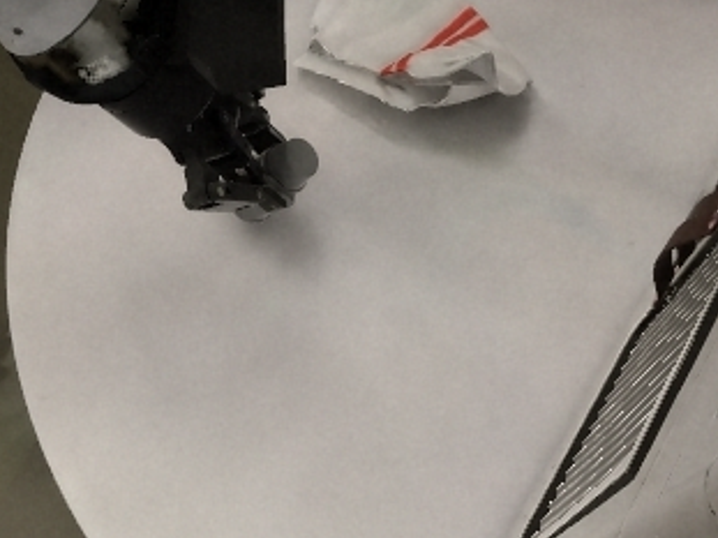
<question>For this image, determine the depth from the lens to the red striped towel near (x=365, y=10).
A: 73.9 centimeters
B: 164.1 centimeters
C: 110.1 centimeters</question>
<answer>A</answer>
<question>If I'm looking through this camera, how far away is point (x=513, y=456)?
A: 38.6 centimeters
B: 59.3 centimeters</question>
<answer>B</answer>
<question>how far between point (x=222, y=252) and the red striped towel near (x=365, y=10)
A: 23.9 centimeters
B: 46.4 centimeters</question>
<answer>A</answer>
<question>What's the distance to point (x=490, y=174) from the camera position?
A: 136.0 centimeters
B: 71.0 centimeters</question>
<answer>B</answer>
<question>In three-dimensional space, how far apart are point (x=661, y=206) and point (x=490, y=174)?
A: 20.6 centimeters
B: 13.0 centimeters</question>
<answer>B</answer>
